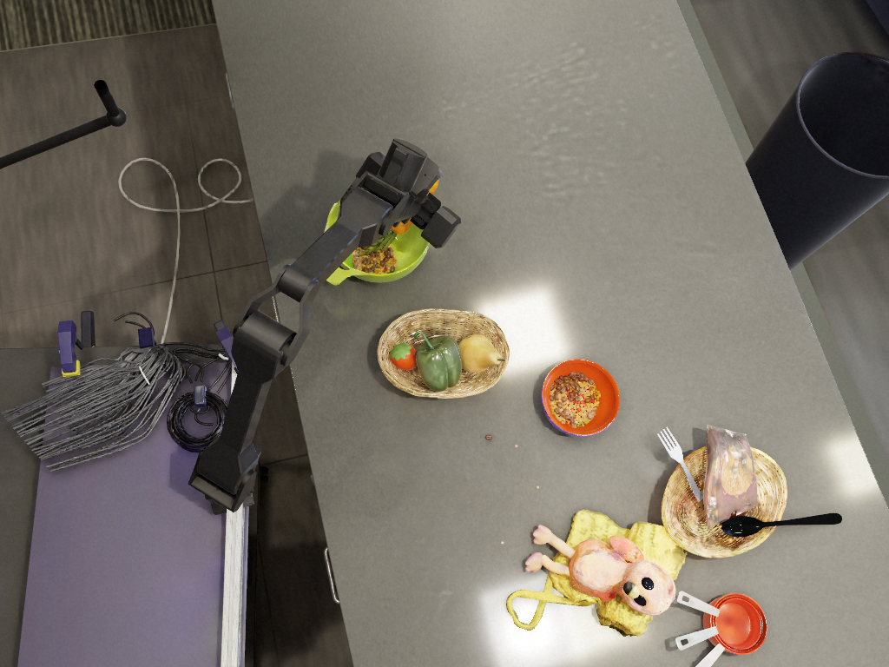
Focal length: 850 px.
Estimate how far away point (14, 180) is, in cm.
258.2
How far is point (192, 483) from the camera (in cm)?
129.5
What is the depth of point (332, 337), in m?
1.519
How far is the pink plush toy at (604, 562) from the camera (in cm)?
132.2
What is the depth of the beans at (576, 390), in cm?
154.3
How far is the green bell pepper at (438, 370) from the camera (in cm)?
151.1
